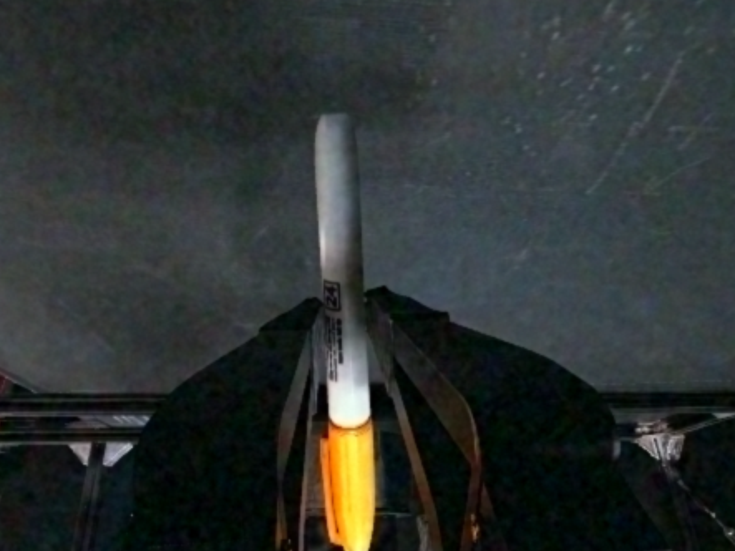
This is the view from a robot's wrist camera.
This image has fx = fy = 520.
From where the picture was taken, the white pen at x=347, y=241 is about 135 millimetres away.
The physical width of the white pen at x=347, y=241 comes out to 11 millimetres.
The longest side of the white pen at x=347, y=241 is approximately 87 millimetres.
